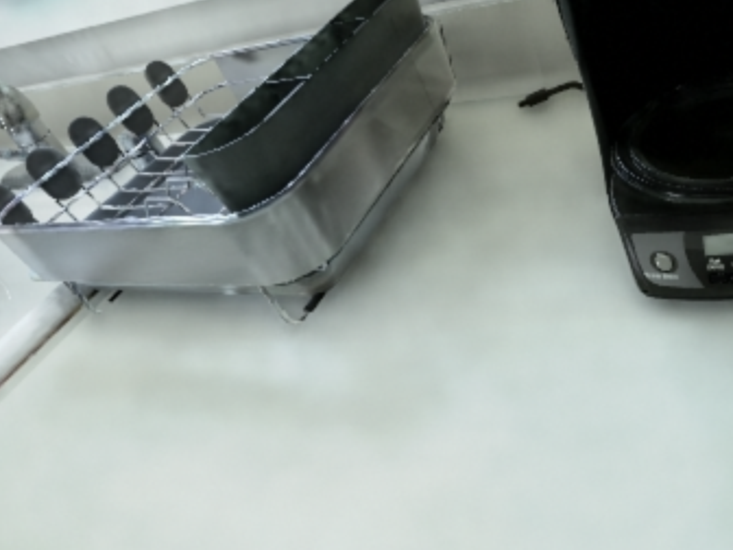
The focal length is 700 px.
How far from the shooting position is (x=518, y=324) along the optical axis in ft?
1.534

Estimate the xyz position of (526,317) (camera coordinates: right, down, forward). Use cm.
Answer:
(11.1, 2.9, 46.9)

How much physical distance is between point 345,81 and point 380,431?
0.271m

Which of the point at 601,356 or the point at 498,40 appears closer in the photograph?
the point at 601,356

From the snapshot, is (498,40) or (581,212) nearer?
(581,212)

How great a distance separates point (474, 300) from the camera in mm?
506

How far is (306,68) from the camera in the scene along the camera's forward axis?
0.583 meters

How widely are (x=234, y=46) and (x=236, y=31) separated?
0.024 m

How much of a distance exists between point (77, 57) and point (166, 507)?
81.6 cm

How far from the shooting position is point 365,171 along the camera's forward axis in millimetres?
557

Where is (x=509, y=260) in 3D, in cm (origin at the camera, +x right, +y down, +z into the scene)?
(11.0, -1.1, 52.2)

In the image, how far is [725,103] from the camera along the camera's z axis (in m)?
0.472

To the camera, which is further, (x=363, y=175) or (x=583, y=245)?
(x=363, y=175)

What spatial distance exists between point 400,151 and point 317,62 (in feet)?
0.332

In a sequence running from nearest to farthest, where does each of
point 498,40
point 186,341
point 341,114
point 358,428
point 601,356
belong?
point 601,356 → point 358,428 → point 341,114 → point 186,341 → point 498,40

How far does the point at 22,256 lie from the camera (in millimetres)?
689

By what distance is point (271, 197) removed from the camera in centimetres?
49.4

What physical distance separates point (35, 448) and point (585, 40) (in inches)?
20.15

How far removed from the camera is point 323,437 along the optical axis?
18.46 inches

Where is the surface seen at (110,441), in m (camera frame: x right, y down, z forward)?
(-0.182, 0.121, 0.563)

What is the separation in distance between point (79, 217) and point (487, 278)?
67.6 cm

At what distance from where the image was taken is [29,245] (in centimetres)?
66.5

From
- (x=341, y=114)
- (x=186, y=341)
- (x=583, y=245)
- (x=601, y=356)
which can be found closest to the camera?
(x=601, y=356)
